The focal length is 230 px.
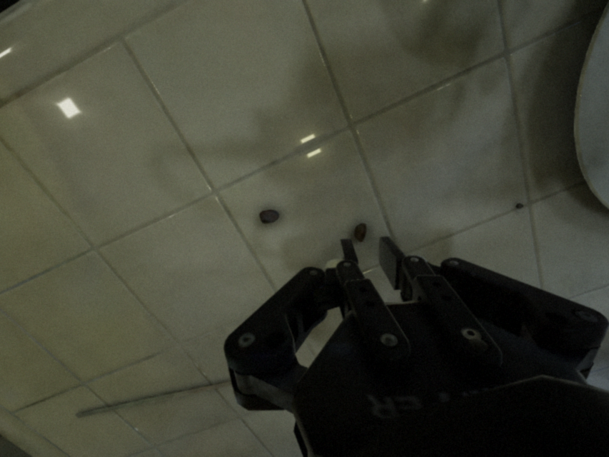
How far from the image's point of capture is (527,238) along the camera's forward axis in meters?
0.177

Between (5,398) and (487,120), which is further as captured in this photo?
(5,398)

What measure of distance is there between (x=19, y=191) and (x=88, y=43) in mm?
120

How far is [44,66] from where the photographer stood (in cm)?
16.3

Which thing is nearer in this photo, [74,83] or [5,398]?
[74,83]

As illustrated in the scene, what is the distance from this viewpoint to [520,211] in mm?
170

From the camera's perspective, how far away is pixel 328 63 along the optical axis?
0.490 feet

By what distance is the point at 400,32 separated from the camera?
0.140m

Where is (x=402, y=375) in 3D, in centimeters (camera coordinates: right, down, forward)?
(2.9, 4.2, 6.3)

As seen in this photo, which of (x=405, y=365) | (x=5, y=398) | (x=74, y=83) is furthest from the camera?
(x=5, y=398)

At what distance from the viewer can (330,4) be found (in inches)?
5.48

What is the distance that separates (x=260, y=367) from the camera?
0.248 ft

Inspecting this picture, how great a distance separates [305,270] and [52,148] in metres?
0.200

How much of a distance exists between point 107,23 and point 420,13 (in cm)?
19.1

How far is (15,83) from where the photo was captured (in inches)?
6.61

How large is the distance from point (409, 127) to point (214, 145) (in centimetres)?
13.9

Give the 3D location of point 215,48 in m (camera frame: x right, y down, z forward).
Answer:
(-0.054, -0.114, 0.152)
